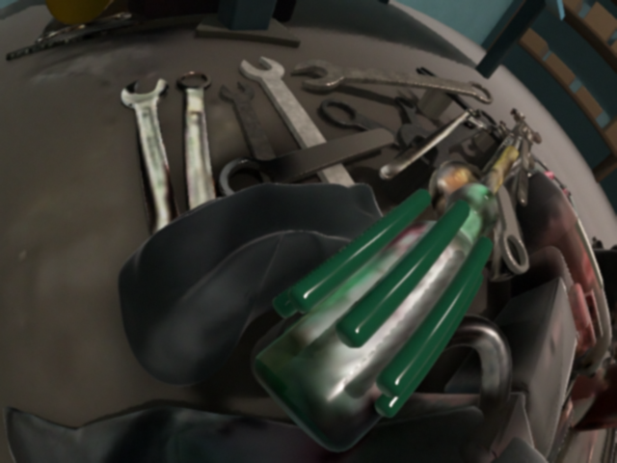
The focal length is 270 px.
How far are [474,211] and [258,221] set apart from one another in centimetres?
6.2

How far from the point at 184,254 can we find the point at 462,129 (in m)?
0.19

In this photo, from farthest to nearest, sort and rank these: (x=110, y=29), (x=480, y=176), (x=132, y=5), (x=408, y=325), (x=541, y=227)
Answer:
1. (x=132, y=5)
2. (x=110, y=29)
3. (x=541, y=227)
4. (x=480, y=176)
5. (x=408, y=325)

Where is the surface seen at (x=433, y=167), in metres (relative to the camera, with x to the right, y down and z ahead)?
(0.062, -0.032, 0.122)

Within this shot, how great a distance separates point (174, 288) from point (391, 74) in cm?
23.7

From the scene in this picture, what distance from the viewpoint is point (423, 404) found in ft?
0.26

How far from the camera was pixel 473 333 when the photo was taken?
0.201 feet

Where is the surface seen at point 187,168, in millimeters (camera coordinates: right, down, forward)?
(-60, -32, 123)

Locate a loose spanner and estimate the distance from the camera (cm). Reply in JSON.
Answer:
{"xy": [314, 163], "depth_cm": 14.2}

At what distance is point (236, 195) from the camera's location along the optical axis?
0.07 metres

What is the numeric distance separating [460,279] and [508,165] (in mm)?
80

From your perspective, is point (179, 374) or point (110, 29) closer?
point (179, 374)

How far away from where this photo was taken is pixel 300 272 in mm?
83

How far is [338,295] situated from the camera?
45mm

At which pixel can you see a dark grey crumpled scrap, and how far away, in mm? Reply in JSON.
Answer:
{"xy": [163, 293], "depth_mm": 75}

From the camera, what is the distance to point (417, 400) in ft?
0.27

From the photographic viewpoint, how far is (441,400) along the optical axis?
0.07 meters

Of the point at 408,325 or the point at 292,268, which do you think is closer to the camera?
the point at 408,325

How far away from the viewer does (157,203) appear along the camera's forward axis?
0.357 feet
